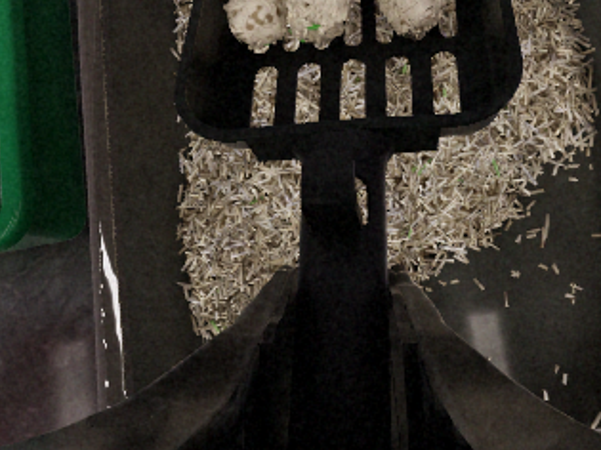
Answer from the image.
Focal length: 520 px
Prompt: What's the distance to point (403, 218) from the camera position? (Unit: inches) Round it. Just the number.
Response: 10

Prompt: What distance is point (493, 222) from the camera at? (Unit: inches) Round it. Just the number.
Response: 10

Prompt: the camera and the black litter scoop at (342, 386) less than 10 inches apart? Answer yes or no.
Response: yes

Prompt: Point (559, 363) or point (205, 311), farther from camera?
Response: point (205, 311)

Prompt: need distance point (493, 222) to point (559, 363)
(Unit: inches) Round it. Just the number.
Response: 3

